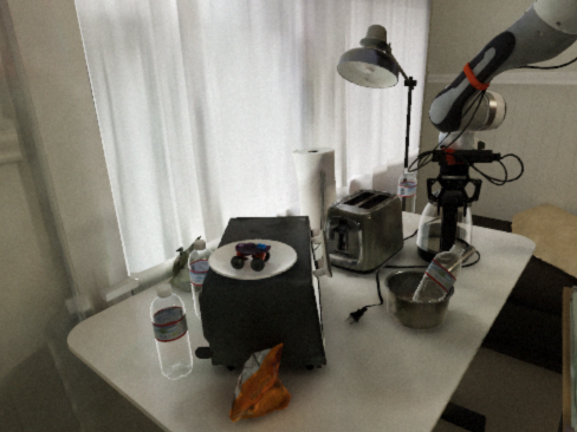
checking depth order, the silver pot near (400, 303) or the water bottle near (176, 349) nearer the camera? water bottle
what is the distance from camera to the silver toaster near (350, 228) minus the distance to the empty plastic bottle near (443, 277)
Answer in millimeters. 215
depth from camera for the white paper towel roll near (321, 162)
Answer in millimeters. 1365
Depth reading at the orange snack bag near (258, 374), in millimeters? 730
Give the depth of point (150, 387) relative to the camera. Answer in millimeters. 804
